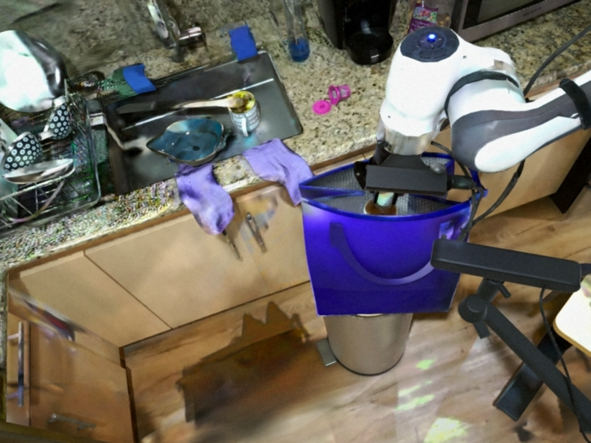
What's the distance to the shiny metal kitchenware at x=33, y=172 from the camera position? 1.15 m
Estimate the distance from the camera to the metal trash can at x=371, y=353. 1.47 m
Depth reading at the cabinet door at x=182, y=257? 1.42 m
distance from camera to the spot at pixel x=169, y=311? 1.69 m
Give me the direct distance from the cabinet door at x=182, y=257 to the rubber glove at x=210, y=204. 0.33 m
The blue bowl at x=174, y=142 or the spot at pixel x=482, y=56, which one's closer? The spot at pixel x=482, y=56
